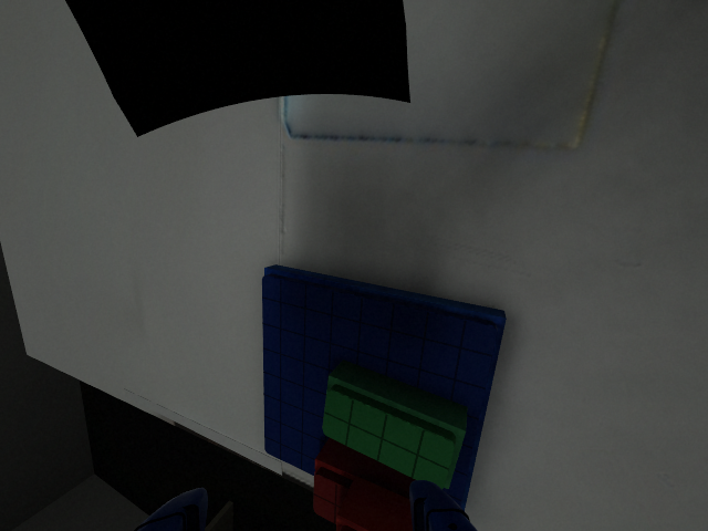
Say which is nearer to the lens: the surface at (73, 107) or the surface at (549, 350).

The surface at (549, 350).

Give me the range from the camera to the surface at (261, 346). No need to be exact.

0.19 m.

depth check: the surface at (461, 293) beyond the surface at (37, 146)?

No.

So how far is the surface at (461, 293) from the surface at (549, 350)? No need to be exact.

0.04 m.

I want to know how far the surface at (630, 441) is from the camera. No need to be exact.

0.10 m.

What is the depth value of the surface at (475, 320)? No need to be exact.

0.11 m.

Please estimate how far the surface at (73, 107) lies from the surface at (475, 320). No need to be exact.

0.32 m.

